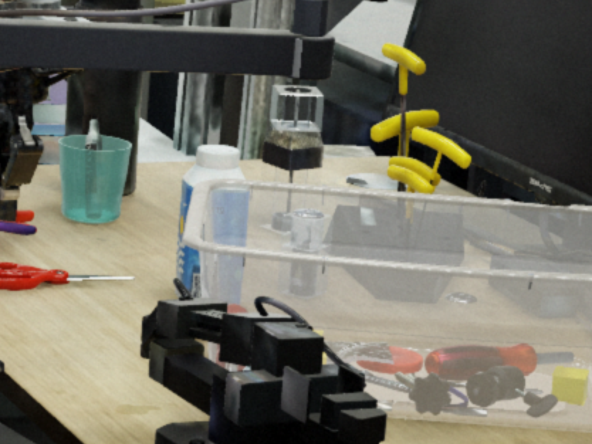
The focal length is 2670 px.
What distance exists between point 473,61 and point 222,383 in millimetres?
1014

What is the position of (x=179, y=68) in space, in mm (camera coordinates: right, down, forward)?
(-78, -102, 1781)

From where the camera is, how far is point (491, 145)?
284.8cm

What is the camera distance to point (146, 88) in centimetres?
457.1

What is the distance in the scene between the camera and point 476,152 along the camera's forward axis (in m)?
2.87

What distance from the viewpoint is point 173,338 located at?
2048 millimetres

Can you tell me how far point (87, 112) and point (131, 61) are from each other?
1.11 meters

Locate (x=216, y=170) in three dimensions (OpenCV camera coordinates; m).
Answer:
(-0.074, -0.047, 2.475)

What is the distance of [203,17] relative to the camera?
332.9 centimetres

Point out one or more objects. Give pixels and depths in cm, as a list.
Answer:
- yellow hex key [393, 53]: 263.1 cm
- teal cup [97, 187]: 276.1 cm

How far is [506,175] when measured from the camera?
9.203 ft

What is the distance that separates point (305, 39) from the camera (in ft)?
5.93

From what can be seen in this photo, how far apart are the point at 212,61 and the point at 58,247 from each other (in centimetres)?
91.6

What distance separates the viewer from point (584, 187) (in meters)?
2.68

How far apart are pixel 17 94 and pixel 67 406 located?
0.52 meters
